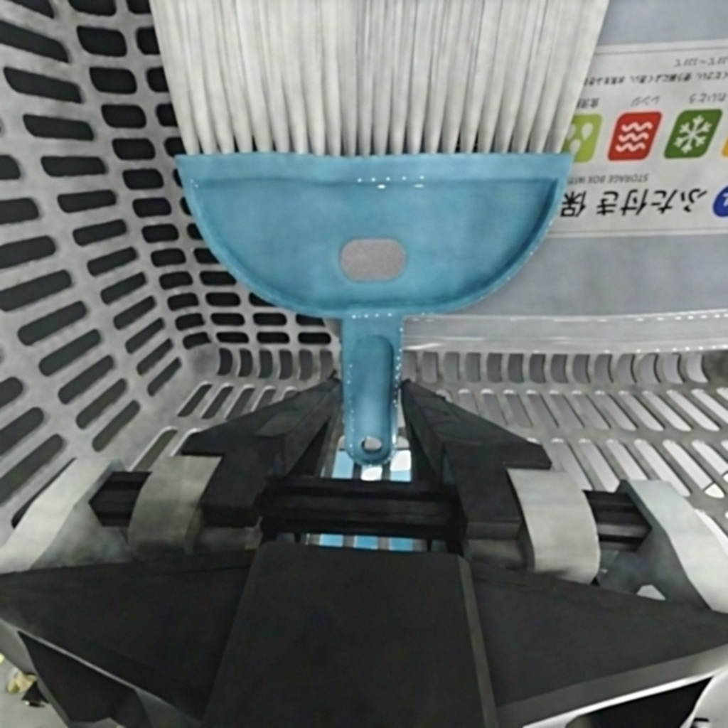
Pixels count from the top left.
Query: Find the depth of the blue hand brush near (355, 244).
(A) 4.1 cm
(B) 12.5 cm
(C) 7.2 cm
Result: (B) 12.5 cm
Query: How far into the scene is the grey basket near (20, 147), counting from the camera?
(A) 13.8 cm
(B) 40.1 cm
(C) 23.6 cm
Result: (A) 13.8 cm
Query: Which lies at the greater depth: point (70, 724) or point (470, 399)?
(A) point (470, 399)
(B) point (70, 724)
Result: (A) point (470, 399)
